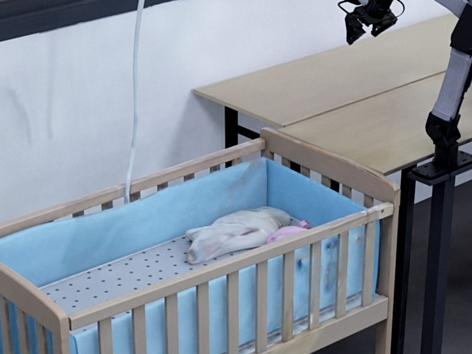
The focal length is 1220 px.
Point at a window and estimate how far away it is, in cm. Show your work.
Pixel: (26, 28)
Edge pixels: (47, 8), (52, 29)
Span in the image = sqrt((52 - 47)**2 + (29 - 8)**2) = 22 px
Actual span ~ 6.0 cm
Depth = focal length * actual span / span in the image = 1220 * 6.0 / 22 = 332.7 cm
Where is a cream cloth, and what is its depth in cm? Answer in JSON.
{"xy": [237, 228], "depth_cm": 330.9}
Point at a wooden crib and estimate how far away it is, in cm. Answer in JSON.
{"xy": [34, 305], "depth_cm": 264.2}
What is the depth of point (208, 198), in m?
3.375
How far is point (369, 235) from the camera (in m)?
3.155
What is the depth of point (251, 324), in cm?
302.5
